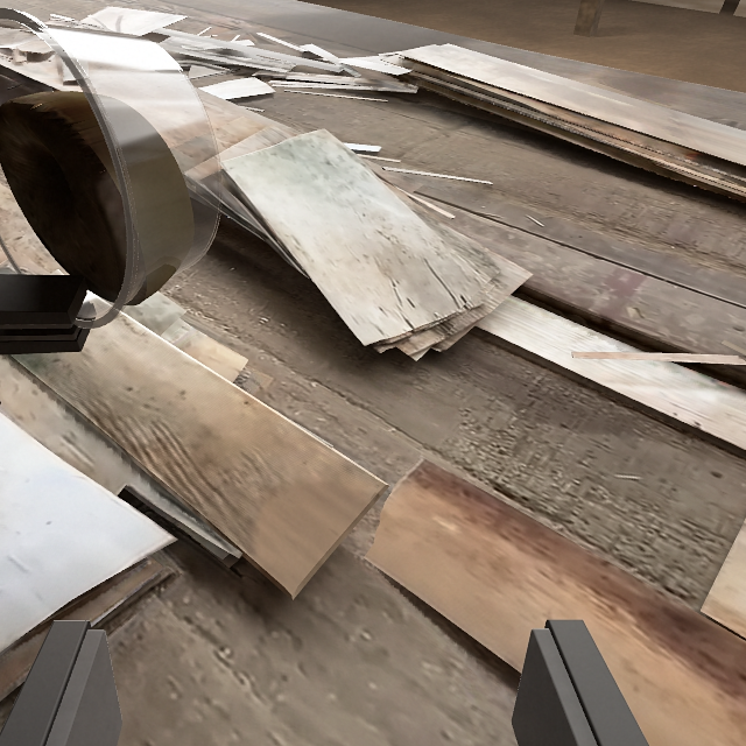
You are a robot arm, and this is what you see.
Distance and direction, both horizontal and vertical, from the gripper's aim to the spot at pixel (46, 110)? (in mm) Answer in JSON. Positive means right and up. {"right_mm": -102, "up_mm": 84}
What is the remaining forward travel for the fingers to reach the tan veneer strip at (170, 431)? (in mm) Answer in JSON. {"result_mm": 345}
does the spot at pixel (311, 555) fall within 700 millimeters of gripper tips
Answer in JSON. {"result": true}
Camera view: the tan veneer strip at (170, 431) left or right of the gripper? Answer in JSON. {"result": "left"}
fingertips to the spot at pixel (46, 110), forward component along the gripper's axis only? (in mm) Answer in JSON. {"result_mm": 186}
